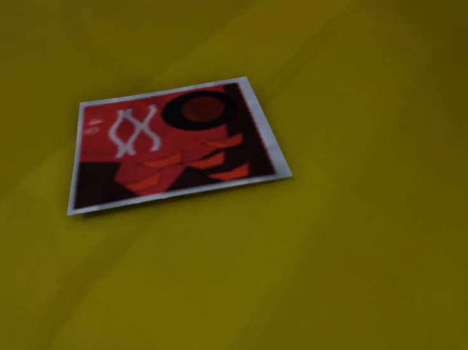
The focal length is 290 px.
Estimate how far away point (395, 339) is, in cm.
7.2
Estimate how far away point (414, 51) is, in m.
0.129
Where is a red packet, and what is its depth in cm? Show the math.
Location: (227, 126)
Edge pixels: (74, 159), (269, 124)
Size in the image = √((269 - 74)² + (159 - 124)²) = 198 px
True size ≈ 6.5 cm
Distance = focal length · true size / size in the image = 290 · 6.5 / 198 = 9.5 cm
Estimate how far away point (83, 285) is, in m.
0.078
